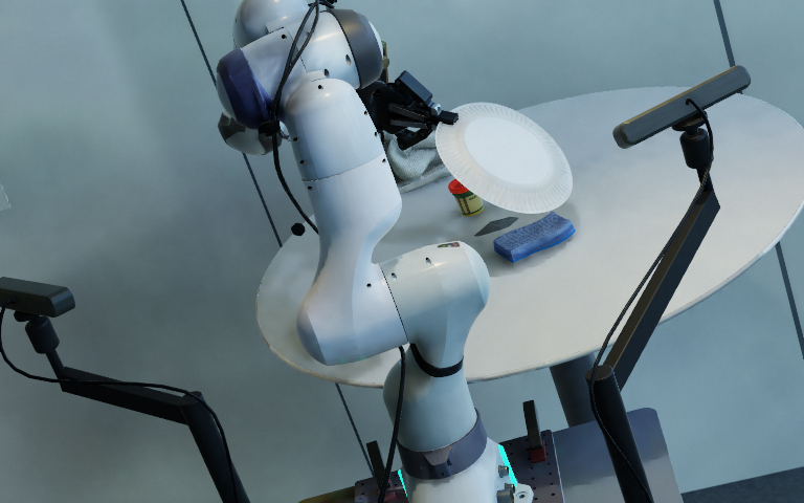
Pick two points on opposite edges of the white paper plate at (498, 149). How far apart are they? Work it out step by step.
True span ≈ 20.3 cm
Edges: (455, 122), (565, 201)
Apparent span = √((565 - 455)² + (201 - 122)²) = 135 px
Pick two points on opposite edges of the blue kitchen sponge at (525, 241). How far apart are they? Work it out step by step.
True span ≈ 12.2 cm
Edges: (498, 254), (570, 220)
Apparent span = √((570 - 498)² + (254 - 220)²) = 80 px
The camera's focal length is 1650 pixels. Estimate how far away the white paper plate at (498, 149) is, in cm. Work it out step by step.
Distance from the camera = focal length × true span / apparent span = 1650 × 20.3 / 135 = 248.1 cm
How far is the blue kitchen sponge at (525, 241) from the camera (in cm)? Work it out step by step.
Distance from the camera = focal length × true span / apparent span = 1650 × 12.2 / 80 = 251.6 cm
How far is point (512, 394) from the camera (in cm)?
360.4
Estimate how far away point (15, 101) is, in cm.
335.5
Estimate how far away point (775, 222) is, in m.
2.365
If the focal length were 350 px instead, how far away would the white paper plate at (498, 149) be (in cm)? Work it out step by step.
Distance from the camera = focal length × true span / apparent span = 350 × 20.3 / 135 = 52.6 cm
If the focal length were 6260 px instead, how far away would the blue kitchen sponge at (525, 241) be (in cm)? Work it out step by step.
Distance from the camera = focal length × true span / apparent span = 6260 × 12.2 / 80 = 954.6 cm
